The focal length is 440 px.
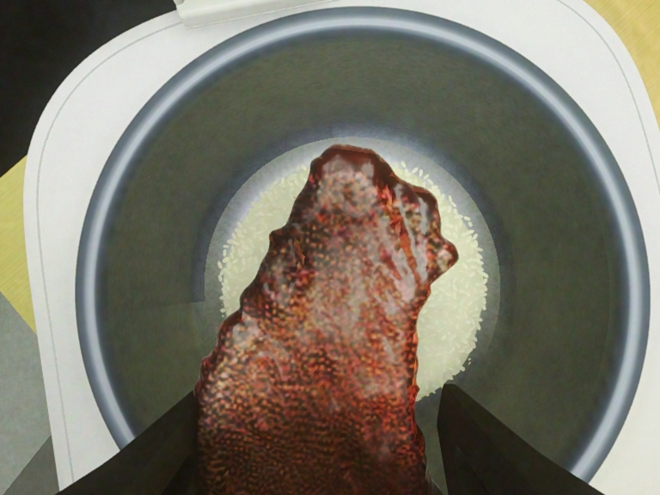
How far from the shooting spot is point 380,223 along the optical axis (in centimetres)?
10.0

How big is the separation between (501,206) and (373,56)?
113mm

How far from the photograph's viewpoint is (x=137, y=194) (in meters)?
0.174

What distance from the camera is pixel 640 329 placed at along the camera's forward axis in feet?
0.497

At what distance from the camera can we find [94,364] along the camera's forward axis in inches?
6.10

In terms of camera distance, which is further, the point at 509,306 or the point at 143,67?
the point at 509,306

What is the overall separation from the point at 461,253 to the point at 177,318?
0.165 m

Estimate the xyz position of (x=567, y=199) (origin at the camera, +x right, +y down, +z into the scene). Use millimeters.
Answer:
(98, -20, 180)

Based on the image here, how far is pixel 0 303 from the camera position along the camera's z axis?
1059 mm

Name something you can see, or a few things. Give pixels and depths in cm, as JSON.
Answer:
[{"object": "brown meat slice", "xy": [328, 351], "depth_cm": 10.2}, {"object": "rice cooker inner pot", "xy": [522, 144], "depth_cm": 18.9}]

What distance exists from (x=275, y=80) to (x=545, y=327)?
0.168 m

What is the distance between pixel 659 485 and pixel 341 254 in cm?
14.4

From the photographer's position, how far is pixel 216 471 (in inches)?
4.07

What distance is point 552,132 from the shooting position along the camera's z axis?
16.6 centimetres

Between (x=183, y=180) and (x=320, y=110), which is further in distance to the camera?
(x=320, y=110)

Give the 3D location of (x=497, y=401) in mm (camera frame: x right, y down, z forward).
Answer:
(84, 77, 220)

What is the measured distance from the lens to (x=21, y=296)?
1.036ft

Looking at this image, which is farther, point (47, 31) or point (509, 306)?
point (47, 31)
